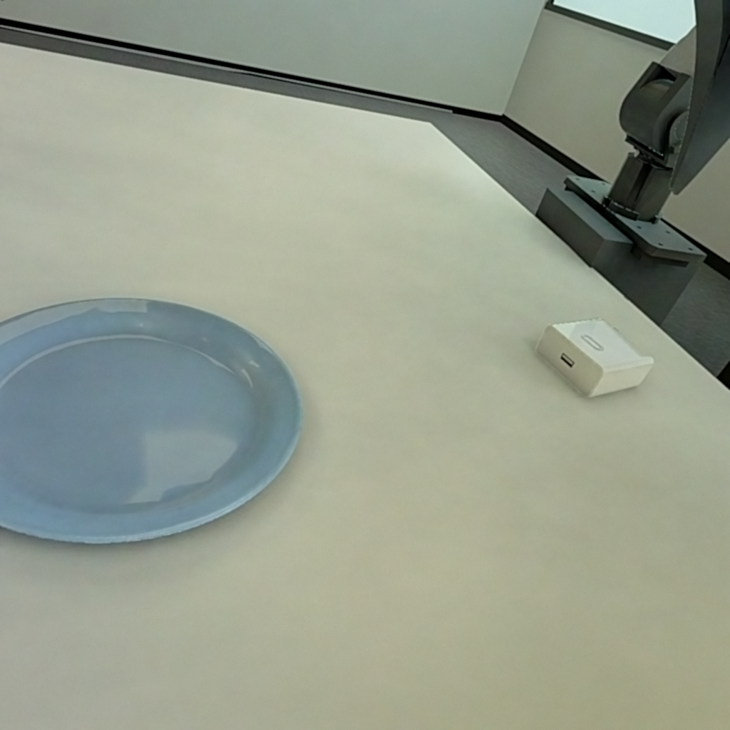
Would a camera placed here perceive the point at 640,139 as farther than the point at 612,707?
Yes

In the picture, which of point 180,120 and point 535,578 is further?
point 180,120

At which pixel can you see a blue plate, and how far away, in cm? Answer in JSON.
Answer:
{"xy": [108, 429], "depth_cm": 28.1}

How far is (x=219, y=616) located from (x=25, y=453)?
0.390ft

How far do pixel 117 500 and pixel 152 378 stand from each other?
8.4 cm

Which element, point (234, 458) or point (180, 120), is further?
point (180, 120)

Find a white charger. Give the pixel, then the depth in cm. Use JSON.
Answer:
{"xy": [580, 351], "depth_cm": 41.0}

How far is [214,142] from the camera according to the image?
64.7cm

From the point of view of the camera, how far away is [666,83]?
1.921ft

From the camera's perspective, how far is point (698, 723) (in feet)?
0.78

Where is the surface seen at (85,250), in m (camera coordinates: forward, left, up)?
(0.408, 0.201, 0.082)

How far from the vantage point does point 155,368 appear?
324 millimetres

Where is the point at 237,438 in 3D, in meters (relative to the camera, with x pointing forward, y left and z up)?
(0.297, 0.067, -0.038)

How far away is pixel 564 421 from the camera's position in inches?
15.10

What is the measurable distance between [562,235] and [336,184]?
271 millimetres

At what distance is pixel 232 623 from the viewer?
223 mm

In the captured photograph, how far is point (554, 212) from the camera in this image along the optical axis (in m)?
0.69

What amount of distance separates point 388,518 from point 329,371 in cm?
11.5

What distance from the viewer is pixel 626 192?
633mm
